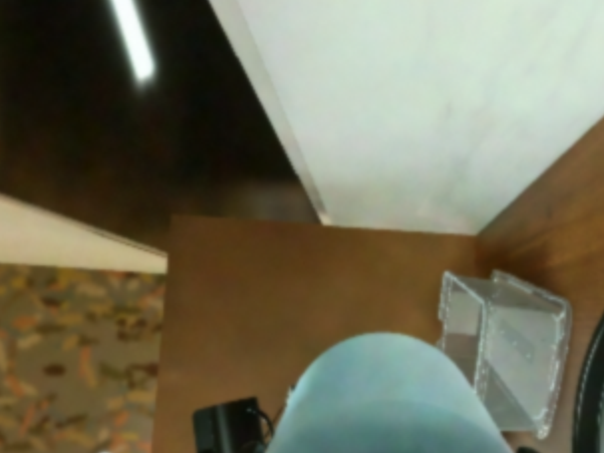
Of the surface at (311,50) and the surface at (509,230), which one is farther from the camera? That would be the surface at (509,230).
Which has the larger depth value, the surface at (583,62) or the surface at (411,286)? Probably the surface at (411,286).
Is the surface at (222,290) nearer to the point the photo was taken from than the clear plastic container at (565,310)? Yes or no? No
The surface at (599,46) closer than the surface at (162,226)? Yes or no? Yes
